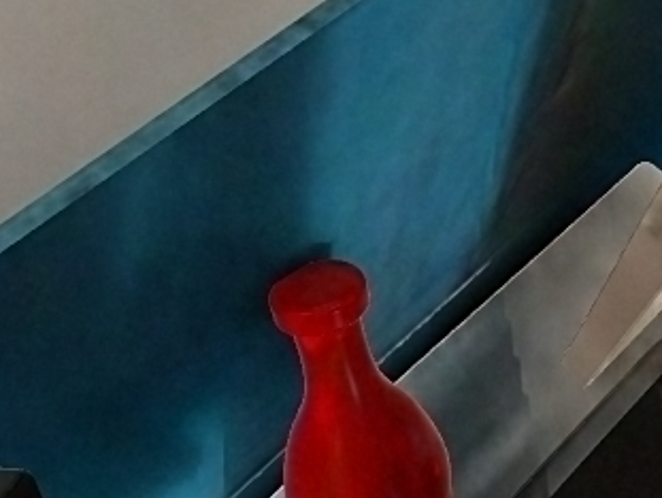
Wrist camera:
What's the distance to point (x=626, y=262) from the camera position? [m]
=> About 0.150 m.
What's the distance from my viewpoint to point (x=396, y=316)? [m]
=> About 0.206 m.
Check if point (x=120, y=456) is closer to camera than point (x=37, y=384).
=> No.
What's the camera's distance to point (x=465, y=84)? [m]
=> About 0.135 m.
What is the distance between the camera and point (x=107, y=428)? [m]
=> About 0.132 m.
